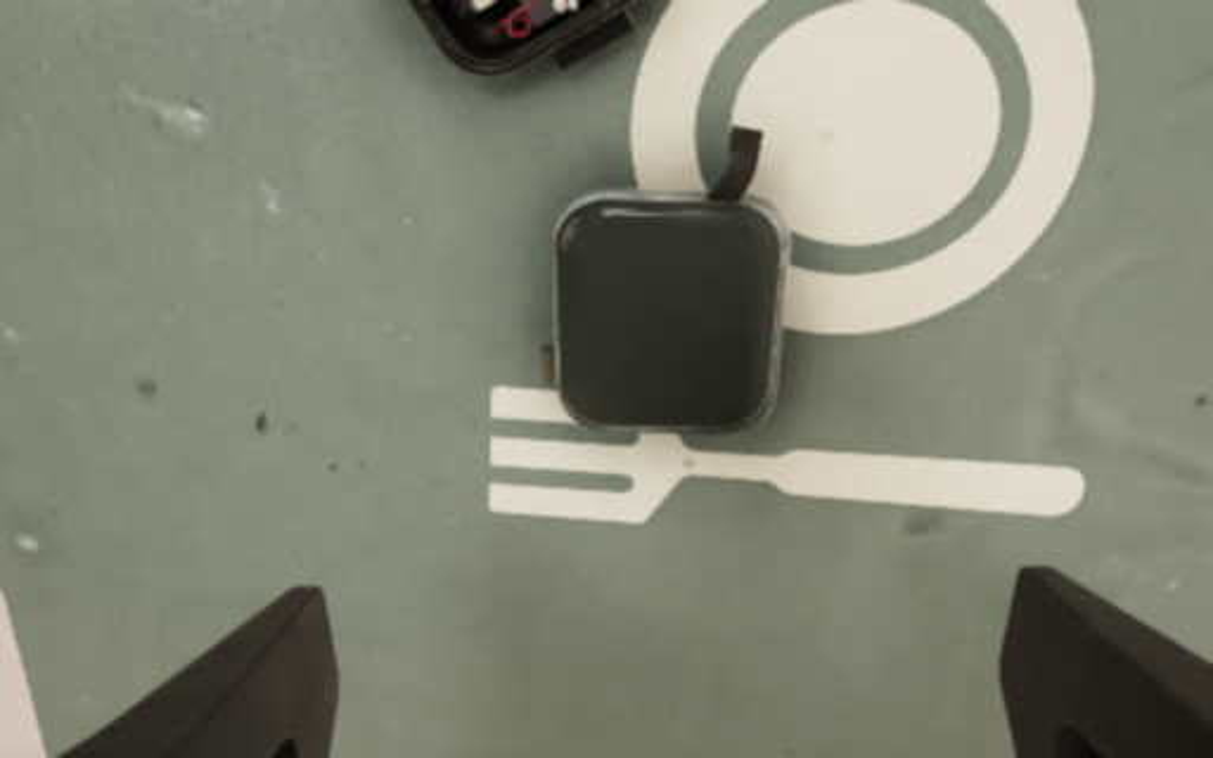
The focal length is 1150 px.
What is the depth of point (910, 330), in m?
0.201
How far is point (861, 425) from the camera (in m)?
0.211
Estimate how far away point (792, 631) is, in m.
0.237
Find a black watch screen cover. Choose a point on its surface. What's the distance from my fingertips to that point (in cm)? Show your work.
Where the fingertips would meet: at (664, 627), depth ≈ 11.5 cm
Black watch screen cover: at (700, 275), depth ≈ 18.2 cm
Forward = object depth − fingertip depth = 18.2 − 11.5 = 6.7 cm
Right of the fingertips ≈ 0.9 cm
Down from the fingertips ≈ -4.1 cm
Distance = √(forward² + right² + down²) = √(6.7² + 0.9² + (-4.1)²) = 7.9 cm
